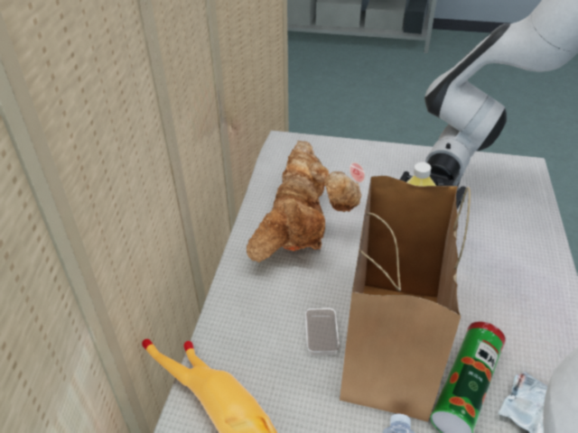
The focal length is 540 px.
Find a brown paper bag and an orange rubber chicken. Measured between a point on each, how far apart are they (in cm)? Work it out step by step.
Brown paper bag: pixel (424, 262), depth ≈ 105.4 cm
Orange rubber chicken: pixel (230, 399), depth ≈ 85.5 cm
Gap in the image plane ≈ 40.7 cm
Depth gap = 105.4 - 85.5 = 19.9 cm
Distance = √(gap in the image plane² + depth gap²) = √(40.7² + 19.9²) = 45.3 cm
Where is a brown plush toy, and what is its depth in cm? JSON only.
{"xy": [306, 182], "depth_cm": 125.0}
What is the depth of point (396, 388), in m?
0.87
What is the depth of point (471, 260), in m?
1.20
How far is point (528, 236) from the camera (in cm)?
125.3
